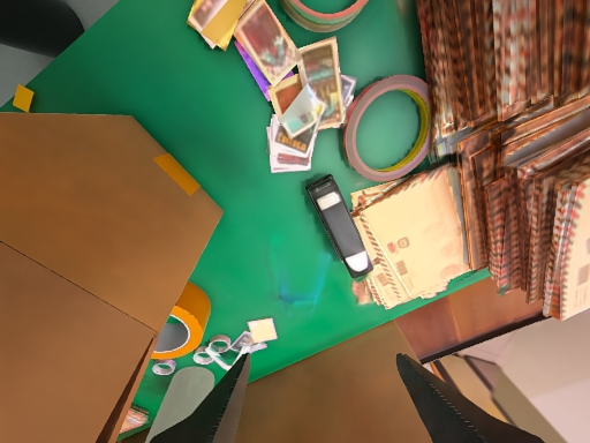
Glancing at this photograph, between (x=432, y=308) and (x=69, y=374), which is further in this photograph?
(x=432, y=308)

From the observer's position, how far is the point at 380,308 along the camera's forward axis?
344 mm

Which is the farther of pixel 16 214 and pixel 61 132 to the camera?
pixel 61 132

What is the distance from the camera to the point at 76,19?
1.577 ft

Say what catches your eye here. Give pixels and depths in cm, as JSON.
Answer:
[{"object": "thin tape ring", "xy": [428, 104], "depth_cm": 19.7}, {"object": "black stapler", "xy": [353, 247], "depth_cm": 22.3}]

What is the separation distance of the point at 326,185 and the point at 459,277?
0.264m

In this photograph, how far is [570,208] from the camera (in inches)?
6.33

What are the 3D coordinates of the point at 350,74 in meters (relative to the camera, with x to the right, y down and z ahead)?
(0.052, -0.138, 0.192)

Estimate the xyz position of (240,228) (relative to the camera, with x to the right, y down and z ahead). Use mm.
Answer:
(-68, 9, 252)

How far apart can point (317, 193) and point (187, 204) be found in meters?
0.123

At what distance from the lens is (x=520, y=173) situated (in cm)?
17.4

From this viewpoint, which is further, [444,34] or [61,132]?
[444,34]

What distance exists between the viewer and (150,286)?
112 millimetres

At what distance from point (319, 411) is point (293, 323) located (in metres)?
0.135

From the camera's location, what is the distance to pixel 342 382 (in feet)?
1.098

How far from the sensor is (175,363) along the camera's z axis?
354mm

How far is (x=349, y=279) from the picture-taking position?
30.8 cm

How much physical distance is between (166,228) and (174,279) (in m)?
0.039
